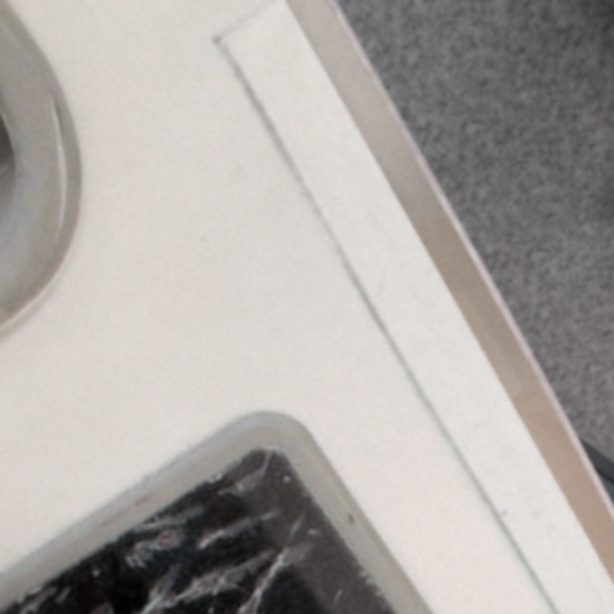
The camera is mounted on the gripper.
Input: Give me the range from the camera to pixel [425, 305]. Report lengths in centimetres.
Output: 17.1 centimetres
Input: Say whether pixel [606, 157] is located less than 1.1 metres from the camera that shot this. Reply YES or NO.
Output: YES
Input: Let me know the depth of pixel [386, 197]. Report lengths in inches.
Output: 6.5 inches
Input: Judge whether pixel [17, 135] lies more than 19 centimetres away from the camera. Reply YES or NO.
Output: NO
